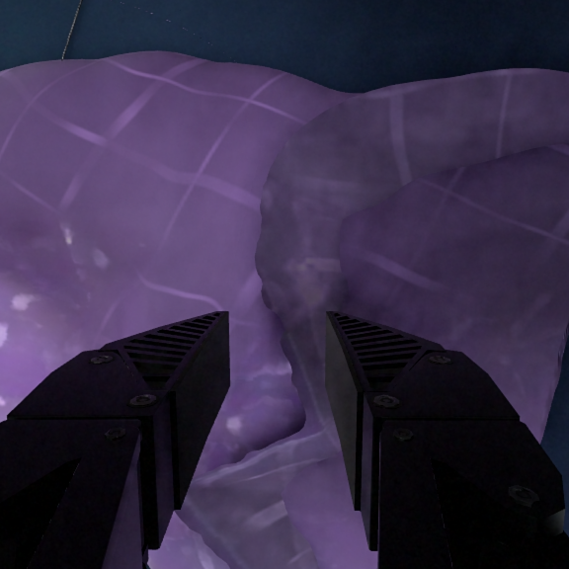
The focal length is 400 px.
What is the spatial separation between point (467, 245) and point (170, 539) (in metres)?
0.18

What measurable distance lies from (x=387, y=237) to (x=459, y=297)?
0.04 m

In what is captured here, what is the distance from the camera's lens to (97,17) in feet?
0.67

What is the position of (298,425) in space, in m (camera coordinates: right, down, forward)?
(0.006, 0.057, 0.165)

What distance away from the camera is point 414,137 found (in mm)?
153

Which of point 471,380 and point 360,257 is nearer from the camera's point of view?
point 471,380

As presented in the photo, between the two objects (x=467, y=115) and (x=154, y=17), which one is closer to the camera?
(x=467, y=115)

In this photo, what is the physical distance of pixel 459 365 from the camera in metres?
0.09

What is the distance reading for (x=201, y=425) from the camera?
0.324 ft

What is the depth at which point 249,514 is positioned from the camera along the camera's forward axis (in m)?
0.16

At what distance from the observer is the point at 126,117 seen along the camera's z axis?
17.9cm

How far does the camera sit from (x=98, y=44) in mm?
204

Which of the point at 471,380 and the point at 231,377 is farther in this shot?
the point at 231,377

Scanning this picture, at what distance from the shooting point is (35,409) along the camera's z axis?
0.07 metres

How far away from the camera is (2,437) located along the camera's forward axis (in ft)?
0.20

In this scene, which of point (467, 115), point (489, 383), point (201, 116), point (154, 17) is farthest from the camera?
point (154, 17)

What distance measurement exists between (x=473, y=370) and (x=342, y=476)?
0.321 ft

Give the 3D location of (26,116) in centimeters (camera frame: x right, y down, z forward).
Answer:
(-12.0, -7.9, 18.8)

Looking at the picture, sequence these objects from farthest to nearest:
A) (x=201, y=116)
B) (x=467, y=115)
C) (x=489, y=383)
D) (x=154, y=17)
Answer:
1. (x=154, y=17)
2. (x=201, y=116)
3. (x=467, y=115)
4. (x=489, y=383)

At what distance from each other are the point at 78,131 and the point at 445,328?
0.18 metres

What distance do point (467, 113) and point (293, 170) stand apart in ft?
0.23

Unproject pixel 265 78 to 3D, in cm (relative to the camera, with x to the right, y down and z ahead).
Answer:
(-0.9, -9.4, 18.2)

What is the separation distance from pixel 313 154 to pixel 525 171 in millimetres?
83
